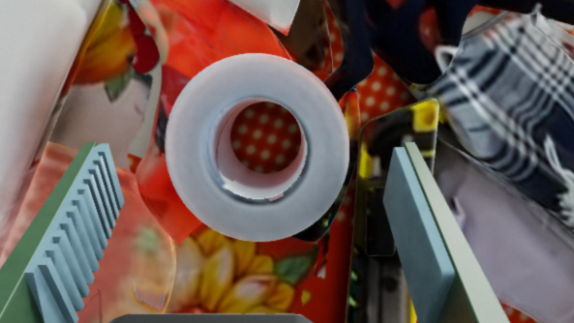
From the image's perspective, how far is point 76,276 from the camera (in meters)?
0.11

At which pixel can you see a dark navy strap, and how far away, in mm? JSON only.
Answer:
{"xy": [430, 17], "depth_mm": 192}

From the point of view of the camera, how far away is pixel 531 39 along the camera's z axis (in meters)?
0.20

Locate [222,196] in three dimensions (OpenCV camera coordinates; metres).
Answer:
(-0.022, 0.011, 0.142)

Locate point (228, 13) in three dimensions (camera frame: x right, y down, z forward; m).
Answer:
(-0.026, -0.066, 0.188)

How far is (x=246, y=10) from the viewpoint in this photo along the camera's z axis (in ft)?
0.59

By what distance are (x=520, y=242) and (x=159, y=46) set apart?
0.590 feet

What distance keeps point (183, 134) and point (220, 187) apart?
0.068 ft

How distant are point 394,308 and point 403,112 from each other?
0.08 m

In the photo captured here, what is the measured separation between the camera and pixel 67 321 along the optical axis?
4.24 inches

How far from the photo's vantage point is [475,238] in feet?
0.63

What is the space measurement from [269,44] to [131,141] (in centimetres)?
7.7

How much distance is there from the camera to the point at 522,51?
0.639ft

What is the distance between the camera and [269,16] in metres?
0.18

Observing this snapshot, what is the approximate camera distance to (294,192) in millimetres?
142
